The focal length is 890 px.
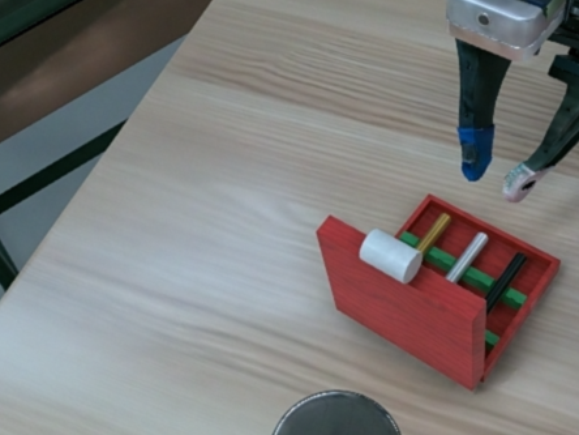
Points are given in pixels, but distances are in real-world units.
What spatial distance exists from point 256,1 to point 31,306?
0.289 meters

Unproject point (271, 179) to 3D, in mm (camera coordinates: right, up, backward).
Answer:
(-11, 25, -578)

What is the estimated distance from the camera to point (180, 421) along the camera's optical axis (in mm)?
489

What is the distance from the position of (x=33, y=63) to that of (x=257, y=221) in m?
0.340

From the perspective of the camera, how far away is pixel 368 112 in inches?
23.64

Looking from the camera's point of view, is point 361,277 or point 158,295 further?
point 158,295

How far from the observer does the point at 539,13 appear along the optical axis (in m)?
0.359

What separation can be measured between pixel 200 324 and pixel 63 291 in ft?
0.301

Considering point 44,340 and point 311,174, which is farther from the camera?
point 311,174

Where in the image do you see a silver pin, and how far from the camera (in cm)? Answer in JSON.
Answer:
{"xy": [477, 247], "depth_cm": 50.8}

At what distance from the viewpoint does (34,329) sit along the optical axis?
0.535m

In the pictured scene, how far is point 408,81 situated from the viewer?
612 millimetres

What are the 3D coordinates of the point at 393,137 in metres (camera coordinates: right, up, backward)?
(0.069, 0.053, -0.585)

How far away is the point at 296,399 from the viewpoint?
488 mm

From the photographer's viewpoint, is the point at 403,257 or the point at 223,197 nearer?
the point at 403,257

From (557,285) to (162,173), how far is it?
26.2 centimetres

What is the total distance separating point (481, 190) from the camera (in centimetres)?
55.2

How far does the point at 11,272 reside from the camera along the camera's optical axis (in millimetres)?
1344
